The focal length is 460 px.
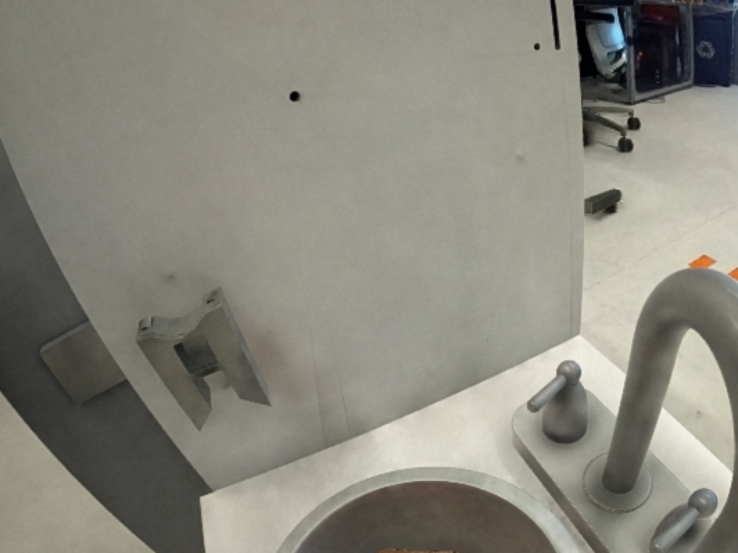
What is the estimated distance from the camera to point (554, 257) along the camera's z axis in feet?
0.923

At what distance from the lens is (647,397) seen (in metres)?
0.155

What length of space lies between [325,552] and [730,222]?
1.571 metres

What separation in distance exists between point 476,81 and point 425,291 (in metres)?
0.119

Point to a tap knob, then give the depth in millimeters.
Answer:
[562,426], 226 millimeters

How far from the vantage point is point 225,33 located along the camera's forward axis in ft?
0.562

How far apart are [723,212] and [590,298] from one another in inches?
29.03

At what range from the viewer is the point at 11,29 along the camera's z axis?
0.448 ft

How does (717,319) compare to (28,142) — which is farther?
(28,142)

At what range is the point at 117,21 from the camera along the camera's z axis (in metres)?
0.153

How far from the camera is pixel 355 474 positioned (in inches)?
10.61

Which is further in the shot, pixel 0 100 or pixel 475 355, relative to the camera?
pixel 475 355

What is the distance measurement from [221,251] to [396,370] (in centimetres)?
13.0

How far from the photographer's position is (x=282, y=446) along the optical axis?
280 mm

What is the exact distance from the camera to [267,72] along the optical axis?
18.4 cm

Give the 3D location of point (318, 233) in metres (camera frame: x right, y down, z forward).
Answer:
(-0.025, -0.021, 0.226)

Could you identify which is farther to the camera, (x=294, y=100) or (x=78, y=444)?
(x=78, y=444)

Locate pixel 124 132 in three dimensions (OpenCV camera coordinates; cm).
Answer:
(-10.6, -6.3, 17.5)
